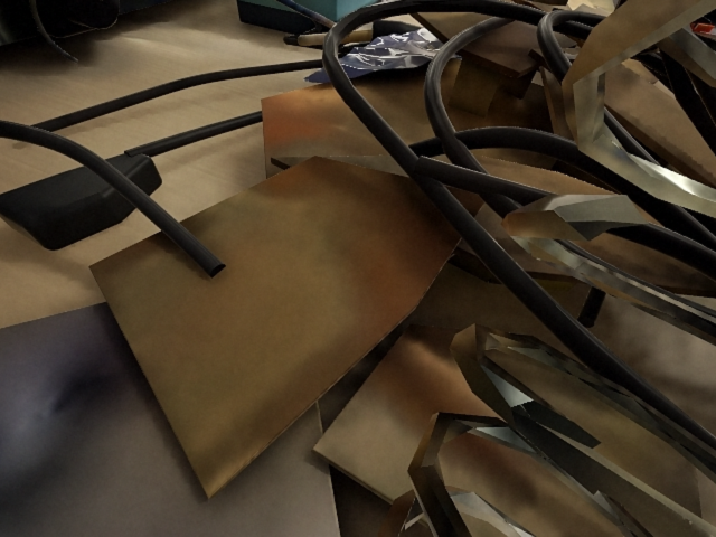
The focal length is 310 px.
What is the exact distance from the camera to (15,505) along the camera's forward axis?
6.4 centimetres

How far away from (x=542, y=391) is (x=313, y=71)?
273 millimetres

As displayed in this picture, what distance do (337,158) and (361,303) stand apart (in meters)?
0.067

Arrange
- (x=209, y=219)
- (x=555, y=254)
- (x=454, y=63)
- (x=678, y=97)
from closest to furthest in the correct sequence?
(x=555, y=254), (x=209, y=219), (x=678, y=97), (x=454, y=63)

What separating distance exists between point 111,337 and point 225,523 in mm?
60

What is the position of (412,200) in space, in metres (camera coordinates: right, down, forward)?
(0.018, -0.023, 0.104)

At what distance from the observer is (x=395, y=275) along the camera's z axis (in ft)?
0.296

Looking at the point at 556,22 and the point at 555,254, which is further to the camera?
the point at 556,22

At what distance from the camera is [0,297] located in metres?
0.107

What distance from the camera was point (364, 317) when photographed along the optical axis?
84 millimetres

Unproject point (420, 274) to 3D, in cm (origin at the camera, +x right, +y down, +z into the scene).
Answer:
(1.8, 0.2, 9.0)

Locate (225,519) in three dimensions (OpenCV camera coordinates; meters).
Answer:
(-0.029, 0.054, 0.066)

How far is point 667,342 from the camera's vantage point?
0.394 feet

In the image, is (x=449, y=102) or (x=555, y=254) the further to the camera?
(x=449, y=102)

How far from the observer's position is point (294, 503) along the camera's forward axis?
6.9 cm

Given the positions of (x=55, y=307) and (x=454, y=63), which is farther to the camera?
(x=454, y=63)

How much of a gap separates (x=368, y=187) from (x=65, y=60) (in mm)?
283

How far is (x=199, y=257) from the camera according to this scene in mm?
92

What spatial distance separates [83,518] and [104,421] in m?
0.019

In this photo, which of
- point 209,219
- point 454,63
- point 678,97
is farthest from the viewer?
point 454,63

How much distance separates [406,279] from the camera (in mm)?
90

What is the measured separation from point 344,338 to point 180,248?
60 mm

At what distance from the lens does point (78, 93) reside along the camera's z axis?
199mm
